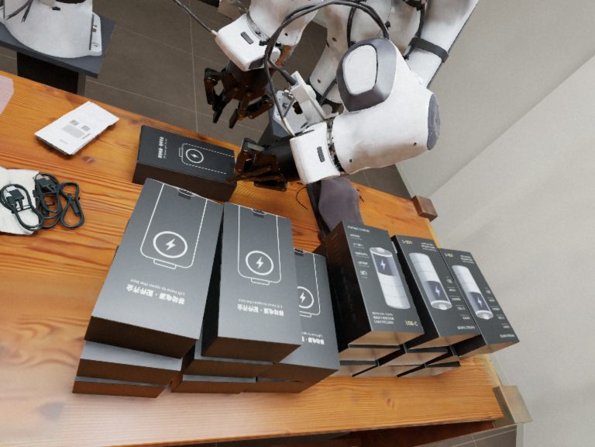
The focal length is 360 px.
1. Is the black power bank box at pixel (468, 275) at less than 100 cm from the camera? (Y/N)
Y
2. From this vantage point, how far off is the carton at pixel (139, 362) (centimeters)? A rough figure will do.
37
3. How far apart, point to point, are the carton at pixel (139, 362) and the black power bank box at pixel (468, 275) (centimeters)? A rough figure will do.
57
